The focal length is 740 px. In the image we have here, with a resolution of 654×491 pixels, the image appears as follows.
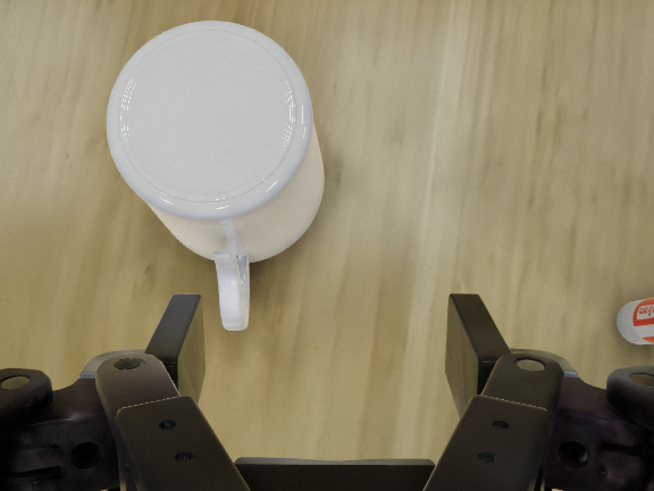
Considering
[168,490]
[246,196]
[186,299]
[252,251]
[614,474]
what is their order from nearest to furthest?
[168,490]
[614,474]
[186,299]
[246,196]
[252,251]

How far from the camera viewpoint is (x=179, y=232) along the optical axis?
26.8 cm

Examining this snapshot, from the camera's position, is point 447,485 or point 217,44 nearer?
point 447,485

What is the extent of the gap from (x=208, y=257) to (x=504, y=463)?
0.221 meters

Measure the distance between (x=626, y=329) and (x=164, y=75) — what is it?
200mm

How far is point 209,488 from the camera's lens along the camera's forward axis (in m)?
0.091

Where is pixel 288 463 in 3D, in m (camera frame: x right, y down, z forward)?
(-0.006, 0.032, 0.109)

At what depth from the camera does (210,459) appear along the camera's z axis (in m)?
0.097

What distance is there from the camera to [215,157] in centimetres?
23.0

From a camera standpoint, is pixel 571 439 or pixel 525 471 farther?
pixel 571 439

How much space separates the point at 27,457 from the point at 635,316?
0.233m

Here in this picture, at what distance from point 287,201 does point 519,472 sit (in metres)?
0.167

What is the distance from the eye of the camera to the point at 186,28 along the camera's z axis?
0.778 ft

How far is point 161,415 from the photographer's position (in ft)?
0.353

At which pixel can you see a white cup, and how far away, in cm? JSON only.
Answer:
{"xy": [256, 193], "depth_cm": 22.9}

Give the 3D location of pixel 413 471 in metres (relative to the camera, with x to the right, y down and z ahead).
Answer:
(0.012, 0.032, 0.106)

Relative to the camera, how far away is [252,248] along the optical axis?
28.2 centimetres

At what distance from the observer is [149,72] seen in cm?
23.5
